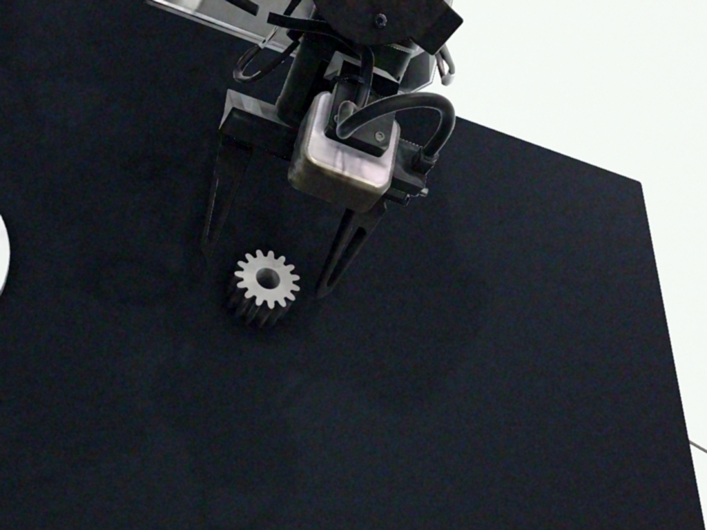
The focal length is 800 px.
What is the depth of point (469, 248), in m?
0.605
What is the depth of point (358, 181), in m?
0.348
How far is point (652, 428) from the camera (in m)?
0.579
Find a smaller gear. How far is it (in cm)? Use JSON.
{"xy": [274, 295], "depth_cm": 48.7}
